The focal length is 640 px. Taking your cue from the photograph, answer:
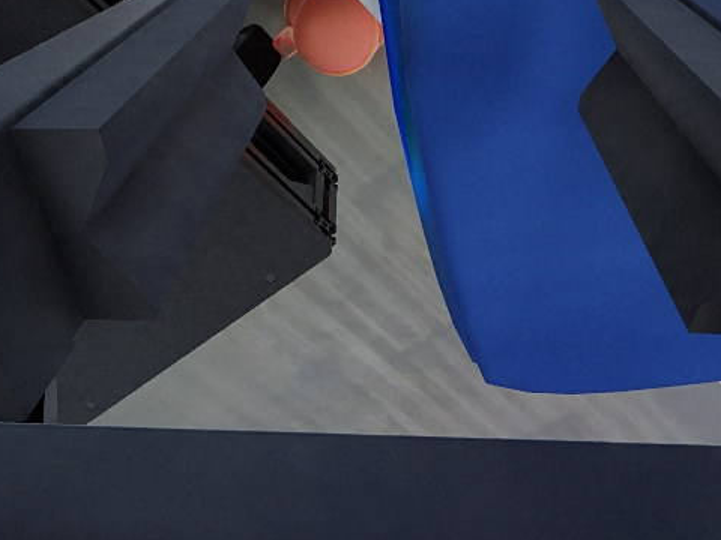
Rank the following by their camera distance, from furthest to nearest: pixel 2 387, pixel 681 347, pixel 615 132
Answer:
pixel 681 347, pixel 615 132, pixel 2 387

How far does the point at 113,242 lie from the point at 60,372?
2.001ft

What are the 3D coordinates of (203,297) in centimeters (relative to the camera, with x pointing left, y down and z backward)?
(13.5, 2.3, -55.6)

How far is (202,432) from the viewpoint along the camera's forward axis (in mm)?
26

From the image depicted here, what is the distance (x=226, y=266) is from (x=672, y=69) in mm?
493

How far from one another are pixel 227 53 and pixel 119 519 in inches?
3.56

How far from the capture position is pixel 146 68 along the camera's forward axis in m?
0.065

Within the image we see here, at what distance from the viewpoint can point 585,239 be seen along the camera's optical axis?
153mm

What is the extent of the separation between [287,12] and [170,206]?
660mm

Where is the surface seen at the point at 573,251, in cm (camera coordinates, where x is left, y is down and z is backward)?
(-5.3, -0.5, -15.6)

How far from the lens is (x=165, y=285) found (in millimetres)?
68

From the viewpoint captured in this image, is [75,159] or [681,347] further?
[681,347]

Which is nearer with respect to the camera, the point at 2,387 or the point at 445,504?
the point at 445,504

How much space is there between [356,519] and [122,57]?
0.200 ft

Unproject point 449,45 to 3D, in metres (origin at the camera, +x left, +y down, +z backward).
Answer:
(-0.018, -0.045, -0.126)

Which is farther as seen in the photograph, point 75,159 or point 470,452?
point 75,159

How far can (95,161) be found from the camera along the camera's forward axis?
55mm

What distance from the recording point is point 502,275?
6.35 inches

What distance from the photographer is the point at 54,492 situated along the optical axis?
2.4cm

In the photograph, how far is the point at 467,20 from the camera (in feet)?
0.403

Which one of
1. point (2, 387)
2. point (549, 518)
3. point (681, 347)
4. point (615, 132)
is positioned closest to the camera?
point (549, 518)

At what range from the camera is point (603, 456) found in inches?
0.94

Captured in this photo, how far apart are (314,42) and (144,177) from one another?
1.956ft
